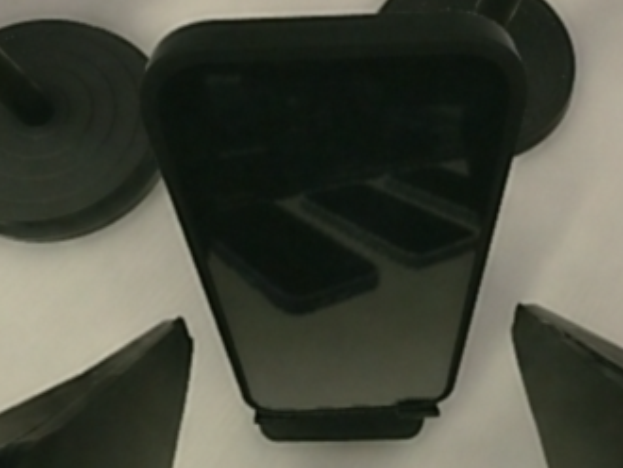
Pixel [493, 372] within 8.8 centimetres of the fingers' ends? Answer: no
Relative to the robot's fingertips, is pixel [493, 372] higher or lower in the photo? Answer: In the photo, pixel [493, 372] appears lower than the robot's fingertips.
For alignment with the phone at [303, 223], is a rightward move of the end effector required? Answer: no
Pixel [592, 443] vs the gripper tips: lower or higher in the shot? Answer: In the shot, pixel [592, 443] appears lower than the gripper tips.
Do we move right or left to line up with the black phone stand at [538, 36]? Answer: Confirmed: right.
